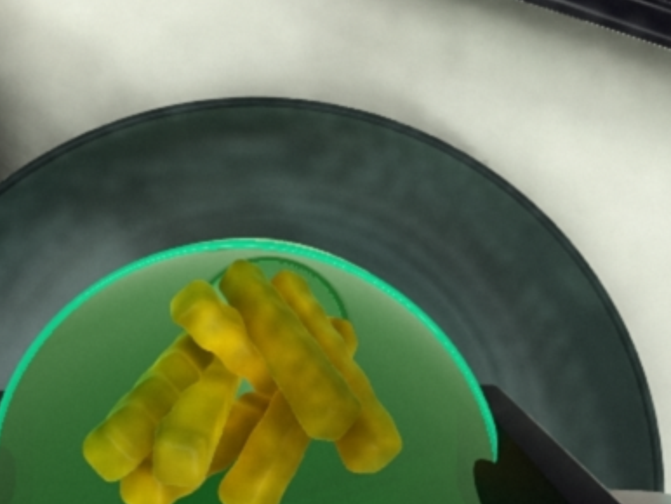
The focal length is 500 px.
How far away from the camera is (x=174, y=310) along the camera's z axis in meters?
0.121

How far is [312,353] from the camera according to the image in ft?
0.386

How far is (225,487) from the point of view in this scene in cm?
11.5

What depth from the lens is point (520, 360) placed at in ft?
0.639

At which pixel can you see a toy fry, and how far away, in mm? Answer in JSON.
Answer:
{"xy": [273, 457], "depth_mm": 118}

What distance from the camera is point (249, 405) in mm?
138

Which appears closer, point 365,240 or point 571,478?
point 571,478

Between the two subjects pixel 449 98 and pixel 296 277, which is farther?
pixel 449 98

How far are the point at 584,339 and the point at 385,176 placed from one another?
85 millimetres

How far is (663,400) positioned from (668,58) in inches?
5.10

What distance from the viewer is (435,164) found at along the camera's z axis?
0.163 meters

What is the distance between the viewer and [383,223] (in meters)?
0.182

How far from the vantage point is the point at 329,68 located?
7.08 inches

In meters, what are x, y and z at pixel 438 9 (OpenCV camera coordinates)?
(0.037, -0.089, 0.183)

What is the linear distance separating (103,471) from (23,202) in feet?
0.299

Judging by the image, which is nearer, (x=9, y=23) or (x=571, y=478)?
(x=571, y=478)

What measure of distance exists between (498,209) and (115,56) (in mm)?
142

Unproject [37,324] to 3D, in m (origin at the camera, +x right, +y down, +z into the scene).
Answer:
(-0.105, 0.025, 0.169)
